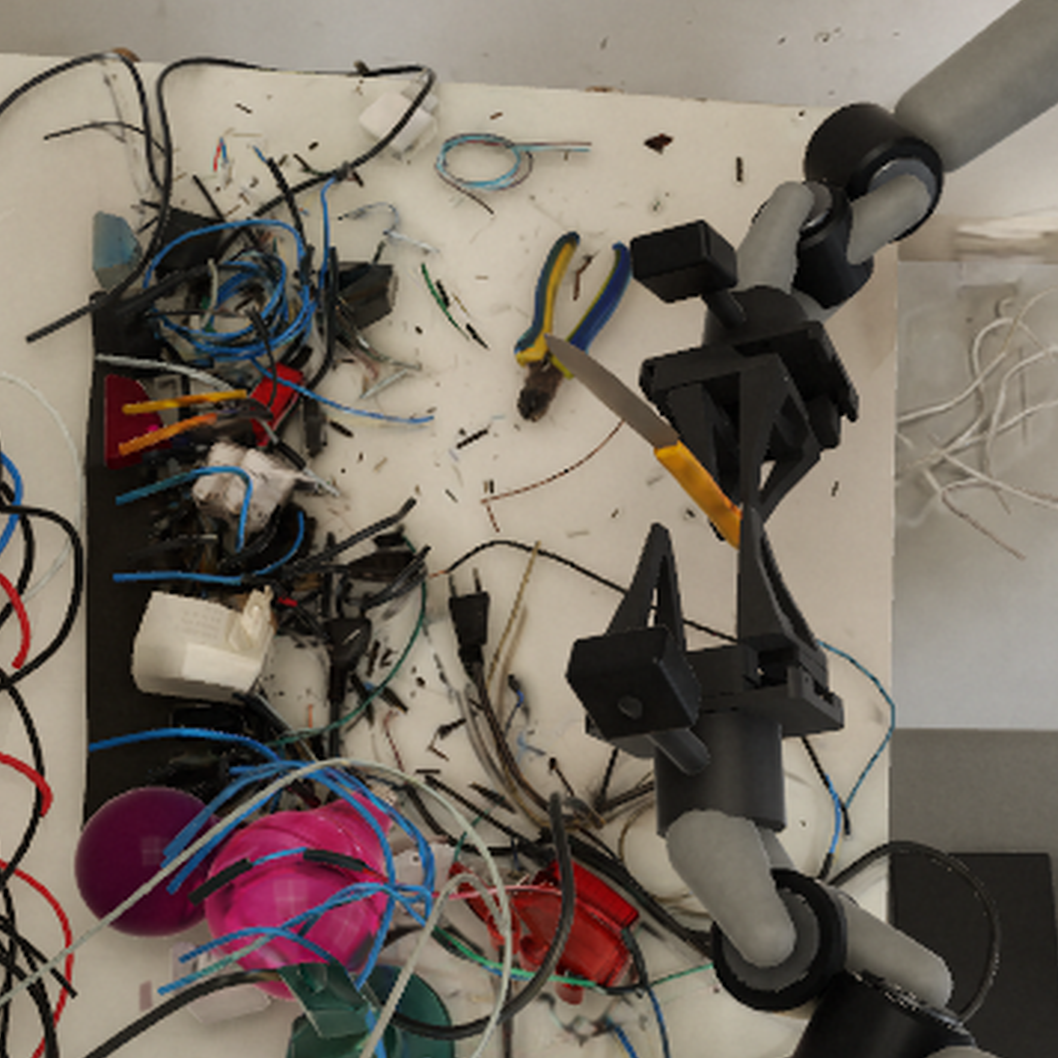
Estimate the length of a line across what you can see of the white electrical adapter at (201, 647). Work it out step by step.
Real size ≈ 7.8 cm
Edges: (133, 651), (276, 643)
Size in pixels = √((276 - 133)² + (651 - 643)²) = 143 px
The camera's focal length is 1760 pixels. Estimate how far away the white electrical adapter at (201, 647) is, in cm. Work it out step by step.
Distance = focal length × real size / size in pixels = 1760 × 7.8 / 143 = 96.0 cm
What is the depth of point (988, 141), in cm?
98.7
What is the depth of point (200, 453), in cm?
107.8
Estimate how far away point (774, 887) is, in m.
0.719
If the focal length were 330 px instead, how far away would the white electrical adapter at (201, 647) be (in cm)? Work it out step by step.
Distance = focal length × real size / size in pixels = 330 × 7.8 / 143 = 18.0 cm
